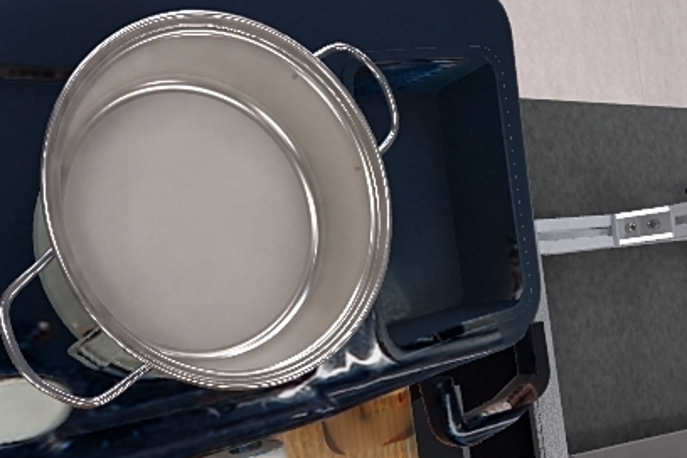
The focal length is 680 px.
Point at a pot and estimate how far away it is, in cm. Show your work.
Location: (179, 179)
Edges: (168, 377), (262, 23)
Size in the image = sqrt((262 - 168)^2 + (377 - 23)^2) = 366 px
Physical size: about 10.0 cm
Depth = focal length * physical size / size in the image = 680 * 10.0 / 366 = 18.6 cm
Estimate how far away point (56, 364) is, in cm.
19.5
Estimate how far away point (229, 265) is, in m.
0.21
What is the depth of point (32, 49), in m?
0.19
